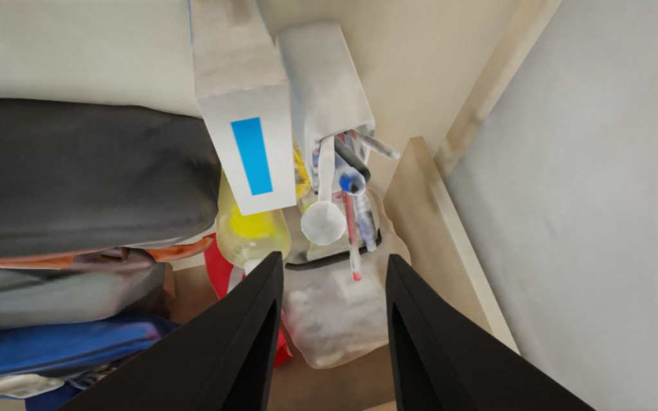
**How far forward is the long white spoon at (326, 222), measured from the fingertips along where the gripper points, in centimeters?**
Around 1.8 cm forward.

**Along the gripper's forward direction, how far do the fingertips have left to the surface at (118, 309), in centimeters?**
Around 16.9 cm forward.

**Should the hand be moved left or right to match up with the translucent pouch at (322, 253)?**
Left, as far as I can tell.

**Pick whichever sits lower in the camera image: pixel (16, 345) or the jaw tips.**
Pixel (16, 345) is lower in the camera image.

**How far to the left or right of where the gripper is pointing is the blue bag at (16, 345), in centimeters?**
Something like 28.8 cm to the left.

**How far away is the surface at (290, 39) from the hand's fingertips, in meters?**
0.222 m from the fingertips.

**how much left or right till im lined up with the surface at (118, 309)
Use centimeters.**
Something like 22.2 cm to the left.

